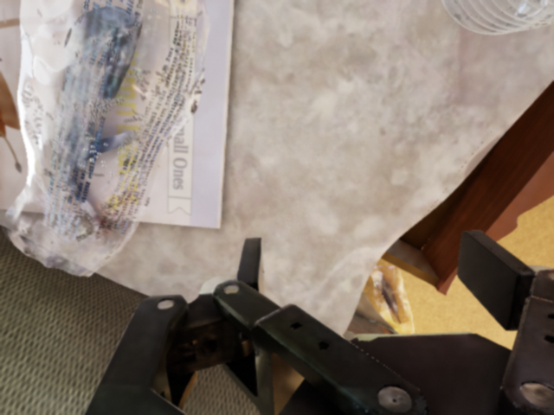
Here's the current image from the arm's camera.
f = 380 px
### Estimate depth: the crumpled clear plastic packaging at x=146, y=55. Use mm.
~184mm.

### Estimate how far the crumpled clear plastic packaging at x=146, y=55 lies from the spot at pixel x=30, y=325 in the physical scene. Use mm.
~165mm.

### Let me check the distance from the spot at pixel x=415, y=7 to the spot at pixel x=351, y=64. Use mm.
~46mm.

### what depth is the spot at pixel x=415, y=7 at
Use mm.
~215mm.

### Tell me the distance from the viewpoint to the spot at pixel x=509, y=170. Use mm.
~428mm.

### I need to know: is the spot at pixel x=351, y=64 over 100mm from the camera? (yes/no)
Yes.

